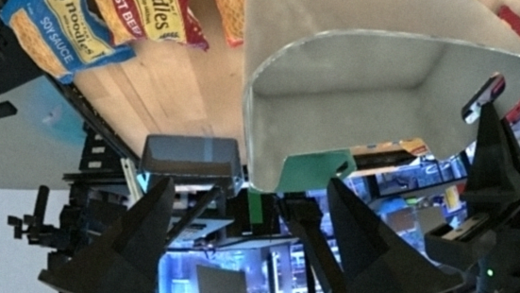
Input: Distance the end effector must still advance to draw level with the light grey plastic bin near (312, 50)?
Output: 93 millimetres
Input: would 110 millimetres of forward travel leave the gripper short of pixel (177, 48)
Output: Yes
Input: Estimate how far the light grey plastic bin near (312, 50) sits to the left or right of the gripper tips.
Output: Right: 44 millimetres
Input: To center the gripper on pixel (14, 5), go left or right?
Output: Left
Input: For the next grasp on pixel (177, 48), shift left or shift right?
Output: Left
